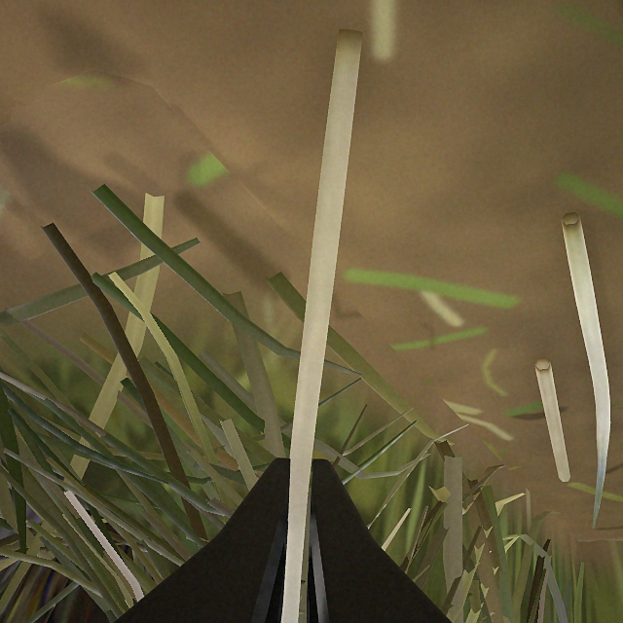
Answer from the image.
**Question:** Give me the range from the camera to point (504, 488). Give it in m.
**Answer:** about 0.259 metres

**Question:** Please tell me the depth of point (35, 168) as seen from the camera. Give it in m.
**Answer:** about 0.138 metres

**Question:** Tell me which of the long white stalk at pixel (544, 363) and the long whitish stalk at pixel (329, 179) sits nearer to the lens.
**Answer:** the long whitish stalk

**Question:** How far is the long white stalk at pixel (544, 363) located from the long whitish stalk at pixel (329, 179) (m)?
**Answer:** about 0.126 metres

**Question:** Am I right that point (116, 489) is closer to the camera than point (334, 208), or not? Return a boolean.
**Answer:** false

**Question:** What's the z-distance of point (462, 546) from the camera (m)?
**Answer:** about 0.209 metres

